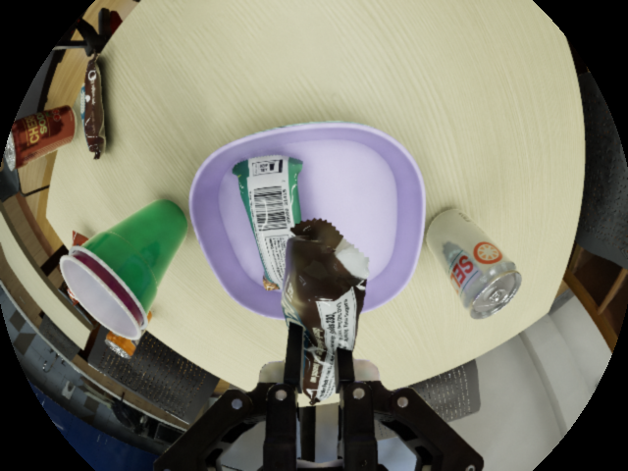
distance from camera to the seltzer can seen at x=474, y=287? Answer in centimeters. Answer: I'd estimate 13.1 centimeters.
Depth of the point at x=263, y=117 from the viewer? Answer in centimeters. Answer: 16.3 centimeters, roughly.
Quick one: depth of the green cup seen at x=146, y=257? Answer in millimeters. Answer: Depth: 141 millimeters.
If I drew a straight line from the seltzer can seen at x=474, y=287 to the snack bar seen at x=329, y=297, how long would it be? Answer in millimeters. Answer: They're about 135 millimeters apart.
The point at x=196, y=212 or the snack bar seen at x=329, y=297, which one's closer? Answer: The snack bar seen at x=329, y=297 is in front.
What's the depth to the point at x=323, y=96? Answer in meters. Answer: That's 0.154 meters.
